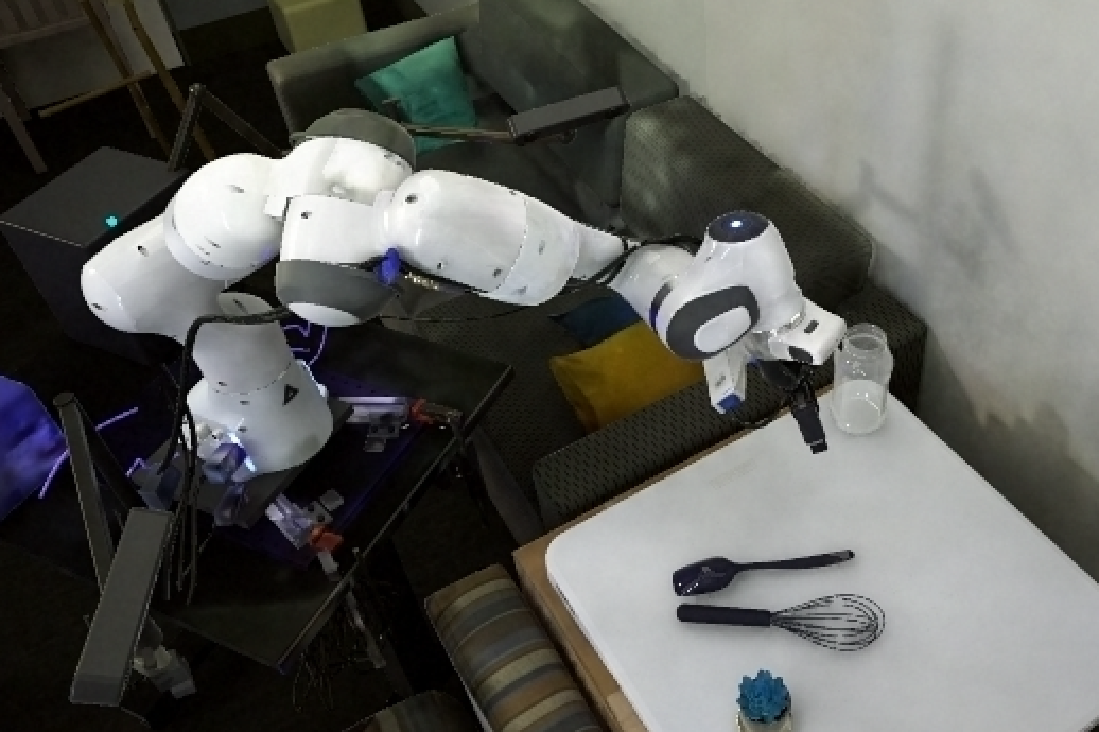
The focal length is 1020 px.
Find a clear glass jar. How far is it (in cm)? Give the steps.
Position in the image: (851, 404)
Opposite edges: (856, 434), (866, 323)
Size in pixels = √((866 - 856)² + (434 - 323)²) = 111 px
True size ≈ 17.5 cm
Distance from the camera = focal length · true size / size in pixels = 1020 · 17.5 / 111 = 160.8 cm
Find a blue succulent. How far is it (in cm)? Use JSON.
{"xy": [762, 703], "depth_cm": 118.1}
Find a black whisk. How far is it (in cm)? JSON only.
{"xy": [711, 614], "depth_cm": 132.0}
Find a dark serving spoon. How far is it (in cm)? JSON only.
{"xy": [722, 573], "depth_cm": 136.2}
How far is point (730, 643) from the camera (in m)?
1.316
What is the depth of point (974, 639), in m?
1.308
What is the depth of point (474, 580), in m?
1.464
